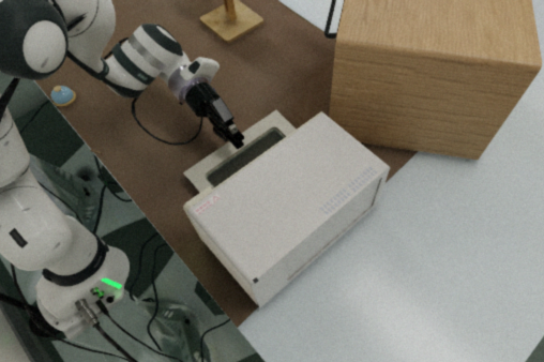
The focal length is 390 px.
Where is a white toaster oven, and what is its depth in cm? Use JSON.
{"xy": [270, 235], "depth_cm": 72.9}
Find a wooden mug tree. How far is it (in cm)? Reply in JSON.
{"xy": [233, 12], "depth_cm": 128.0}
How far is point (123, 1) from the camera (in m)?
1.377
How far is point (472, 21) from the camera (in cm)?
81.6
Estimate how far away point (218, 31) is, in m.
1.276
